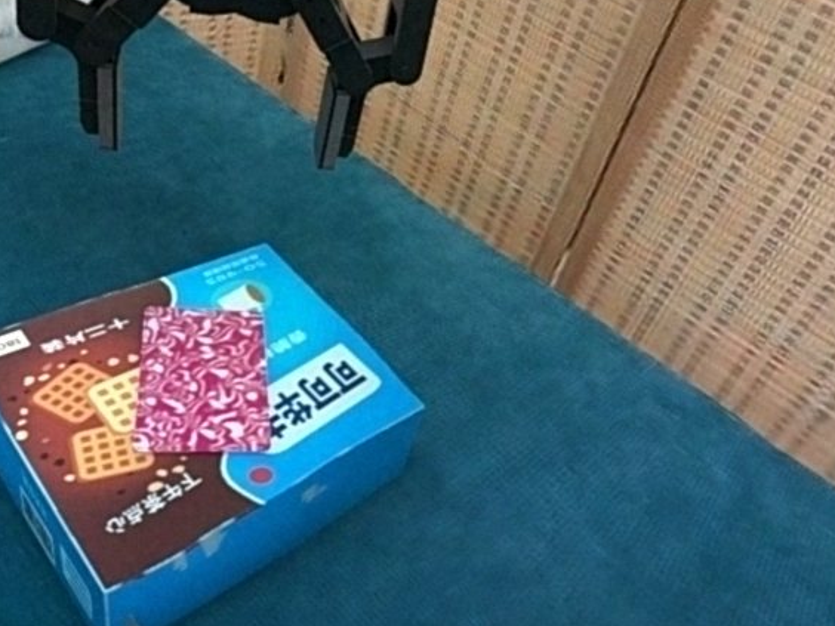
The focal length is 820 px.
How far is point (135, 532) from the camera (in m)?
0.316
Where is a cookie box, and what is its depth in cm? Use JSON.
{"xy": [148, 536], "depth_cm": 31.6}
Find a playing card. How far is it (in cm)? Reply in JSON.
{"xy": [225, 361], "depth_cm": 38.6}
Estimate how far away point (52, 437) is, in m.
0.338
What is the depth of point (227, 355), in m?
0.389
